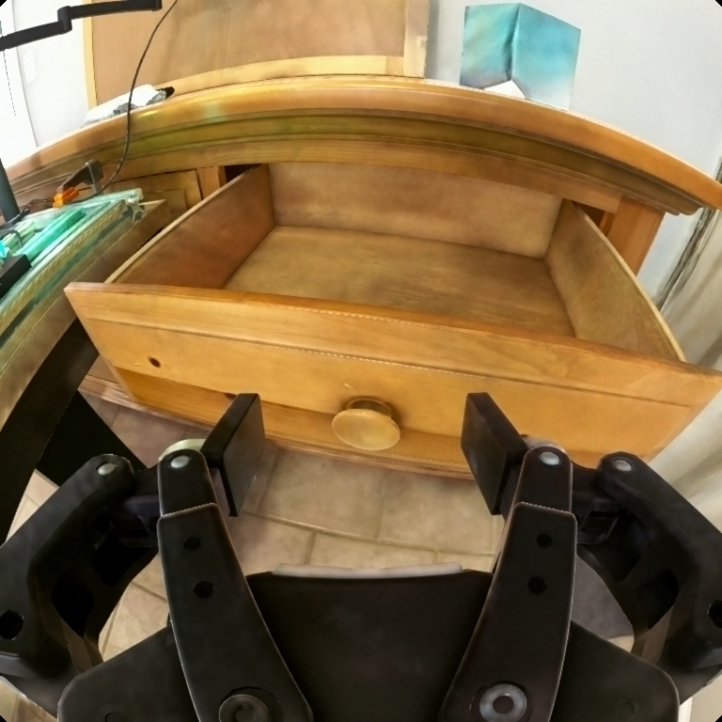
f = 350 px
1. How far is the teal tissue box seen at column 525, row 66 located from the point at column 223, row 53?
0.631 metres
2. How far does the teal tissue box seen at column 525, row 66 lie from the point of view of this shot?
0.273 metres
3. Of the point at column 223, row 53 and the point at column 673, row 539, which one is farther from the camera?
the point at column 223, row 53
